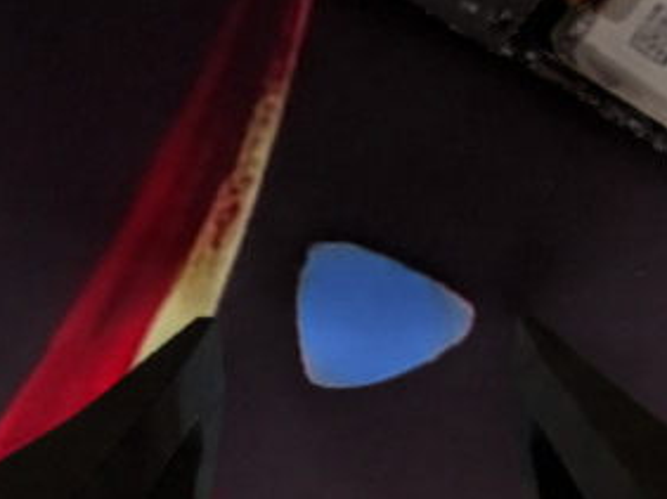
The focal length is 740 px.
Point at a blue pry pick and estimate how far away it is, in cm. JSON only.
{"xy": [393, 303], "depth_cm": 11.9}
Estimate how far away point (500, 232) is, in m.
0.12
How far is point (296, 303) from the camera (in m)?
0.12
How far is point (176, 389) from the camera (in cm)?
8.9
